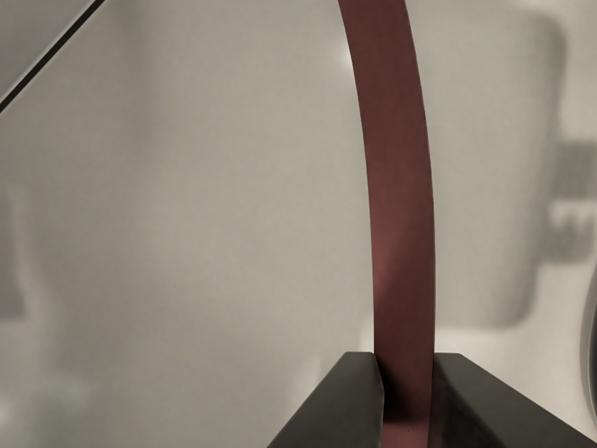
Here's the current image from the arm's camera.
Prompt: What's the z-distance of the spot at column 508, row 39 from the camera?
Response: About 149 mm from the camera.

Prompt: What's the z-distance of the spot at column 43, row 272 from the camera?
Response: About 166 mm from the camera.

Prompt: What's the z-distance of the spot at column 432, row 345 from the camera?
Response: About 103 mm from the camera.

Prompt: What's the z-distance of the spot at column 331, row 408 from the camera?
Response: About 86 mm from the camera.

